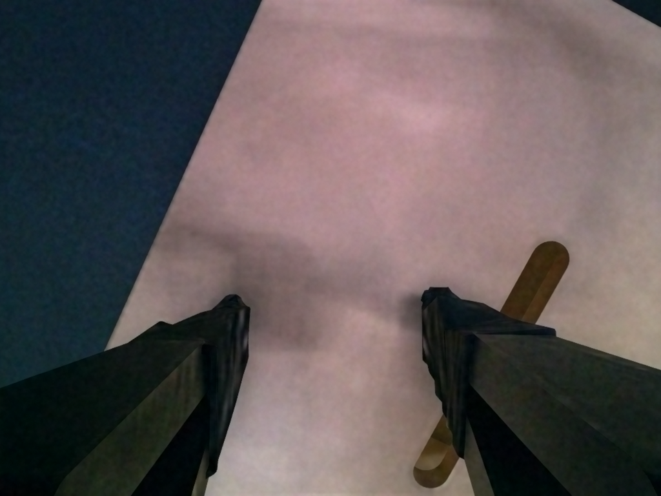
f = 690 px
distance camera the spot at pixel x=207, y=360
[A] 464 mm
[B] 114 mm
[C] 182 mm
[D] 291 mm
B
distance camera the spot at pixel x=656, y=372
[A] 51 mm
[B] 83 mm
B
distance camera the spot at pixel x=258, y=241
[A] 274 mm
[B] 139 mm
B
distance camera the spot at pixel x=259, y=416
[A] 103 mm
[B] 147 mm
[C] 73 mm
B
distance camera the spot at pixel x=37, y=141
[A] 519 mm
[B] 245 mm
B
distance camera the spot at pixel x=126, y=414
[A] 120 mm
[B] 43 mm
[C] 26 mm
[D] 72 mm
D
